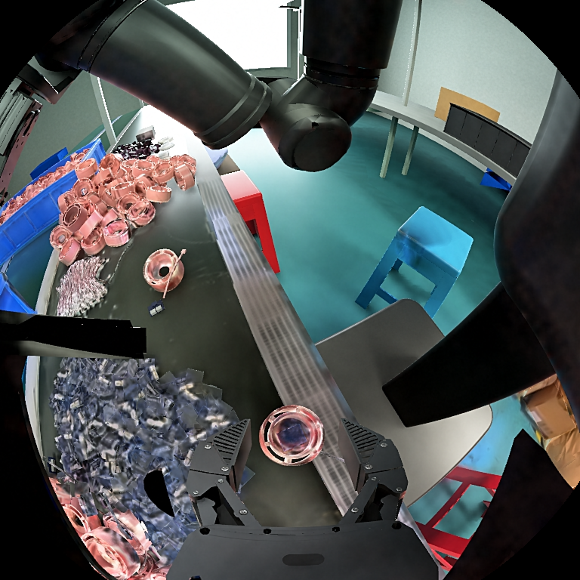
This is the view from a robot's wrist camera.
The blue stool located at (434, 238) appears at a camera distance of 75.7 cm.
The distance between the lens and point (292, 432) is 18.5 cm.
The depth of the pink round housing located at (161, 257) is 30.1 cm.
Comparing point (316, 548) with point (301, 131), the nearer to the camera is point (316, 548).
